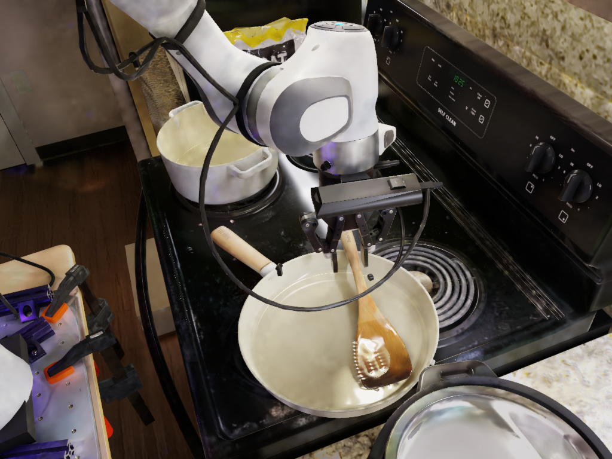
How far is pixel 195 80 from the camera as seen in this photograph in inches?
25.58

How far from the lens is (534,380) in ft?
2.699

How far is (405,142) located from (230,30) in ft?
1.530

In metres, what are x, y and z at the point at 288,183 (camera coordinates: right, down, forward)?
(-0.037, -0.096, 1.145)

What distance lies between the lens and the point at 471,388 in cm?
58.9

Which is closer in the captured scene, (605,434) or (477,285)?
(605,434)

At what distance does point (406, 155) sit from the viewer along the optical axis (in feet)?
3.844

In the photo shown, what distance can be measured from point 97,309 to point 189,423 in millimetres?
288

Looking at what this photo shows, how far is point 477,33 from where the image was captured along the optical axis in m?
1.022

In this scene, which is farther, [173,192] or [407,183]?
[173,192]

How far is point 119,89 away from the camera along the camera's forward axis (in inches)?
77.93

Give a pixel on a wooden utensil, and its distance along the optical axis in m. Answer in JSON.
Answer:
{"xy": [389, 337], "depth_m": 0.801}

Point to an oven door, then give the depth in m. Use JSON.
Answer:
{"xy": [171, 397], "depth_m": 0.861}

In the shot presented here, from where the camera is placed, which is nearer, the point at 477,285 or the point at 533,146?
the point at 533,146

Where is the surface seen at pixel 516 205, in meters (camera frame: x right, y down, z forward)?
(0.352, -0.041, 0.912)

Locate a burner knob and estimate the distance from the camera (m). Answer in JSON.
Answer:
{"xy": [539, 155], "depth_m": 0.766}

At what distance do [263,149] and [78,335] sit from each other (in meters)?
0.460

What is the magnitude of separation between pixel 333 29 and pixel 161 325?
1.571 m

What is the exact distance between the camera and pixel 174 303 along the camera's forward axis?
919mm

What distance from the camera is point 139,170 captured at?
122.1 centimetres
